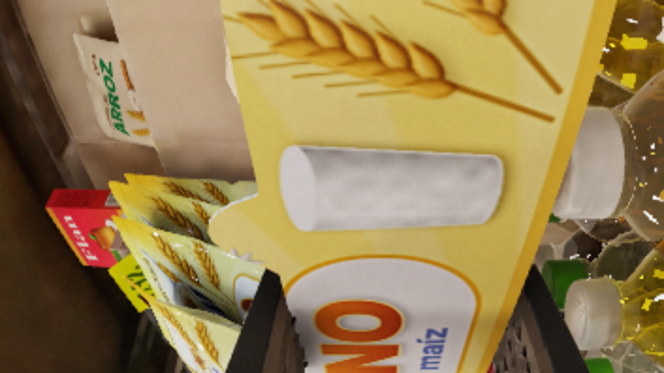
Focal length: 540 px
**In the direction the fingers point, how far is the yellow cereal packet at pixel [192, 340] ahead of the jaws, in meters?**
~0.085 meters.

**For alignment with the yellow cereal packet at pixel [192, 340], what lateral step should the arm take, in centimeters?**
Left by 8.7 centimeters.

